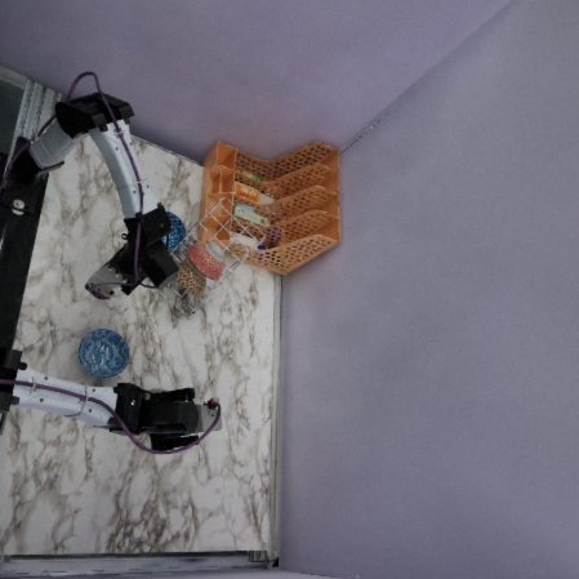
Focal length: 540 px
Input: How far off is the spot at pixel (503, 348) from the spot at pixel (485, 449) (cm)?
Output: 19 cm
Input: How far off is the orange plastic file organizer at (321, 232) from the brown patterned bowl at (197, 280) (cm)?
Output: 44 cm
Input: How far off is the spot at pixel (314, 39) from the spot at pixel (470, 270) (cm)?
Output: 68 cm
Input: How far off is the spot at pixel (138, 294) from the spot at pixel (68, 133) (cm)?
Output: 49 cm
Input: quick q: the orange plastic file organizer at (321, 232) farther from cam than the spot at pixel (470, 270)? Return a boolean.
Output: True
